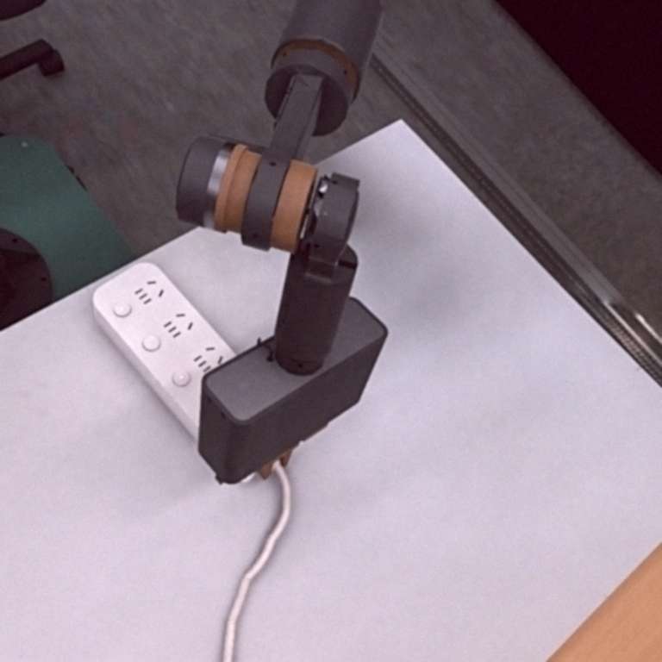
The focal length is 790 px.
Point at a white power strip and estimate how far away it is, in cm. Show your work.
Location: (161, 319)
Edges: (139, 372), (203, 318)
Size in the image = √((203 - 139)² + (372 - 318)²) = 84 px
Real size ≈ 7.3 cm
Depth = focal length · real size / size in the image = 790 · 7.3 / 84 = 68.7 cm
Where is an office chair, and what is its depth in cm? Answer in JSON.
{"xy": [22, 58], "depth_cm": 163.2}
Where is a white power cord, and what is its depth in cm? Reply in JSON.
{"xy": [229, 624], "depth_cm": 61.0}
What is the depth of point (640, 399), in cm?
77.7
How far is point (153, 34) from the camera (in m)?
1.85
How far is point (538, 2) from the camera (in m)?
1.96
